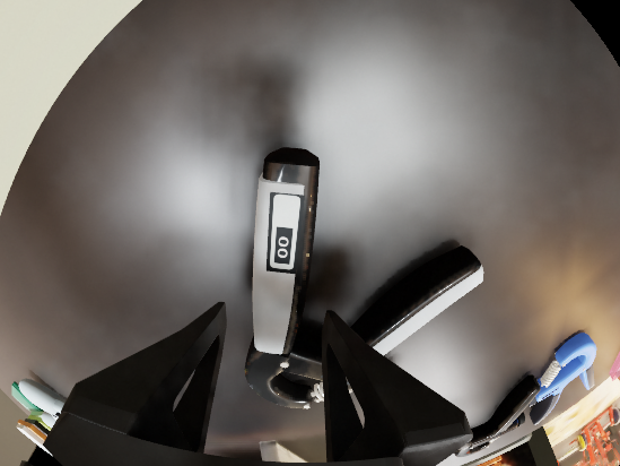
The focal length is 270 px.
**Question:** how far away is the point at (x=536, y=162) from the camera in this shot
**Answer:** around 86 mm

**Question:** What's the forward offset of the point at (x=462, y=229) from the fingertips along the tool axis?
**Answer:** around 18 mm

**Question:** Estimate how far the point at (x=424, y=32) sits to the left or right of the gripper tips.
**Answer:** 61 mm to the right

**Question:** Is the closest approach of the TCP's axis to the point at (x=462, y=229) within 50 mm?
**Answer:** nope

